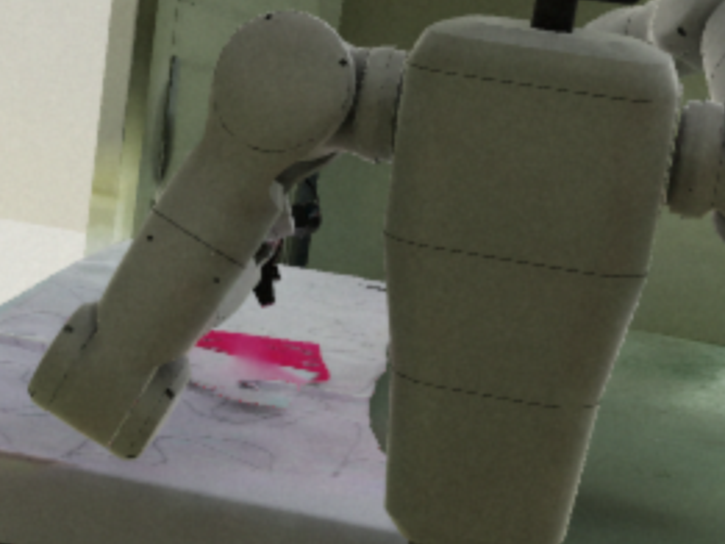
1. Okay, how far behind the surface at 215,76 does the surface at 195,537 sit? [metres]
0.24 metres
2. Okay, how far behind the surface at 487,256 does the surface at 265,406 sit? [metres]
0.60 metres
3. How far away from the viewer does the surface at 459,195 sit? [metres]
1.45 metres
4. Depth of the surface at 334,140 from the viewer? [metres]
1.54 metres
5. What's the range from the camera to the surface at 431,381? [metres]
1.50 metres
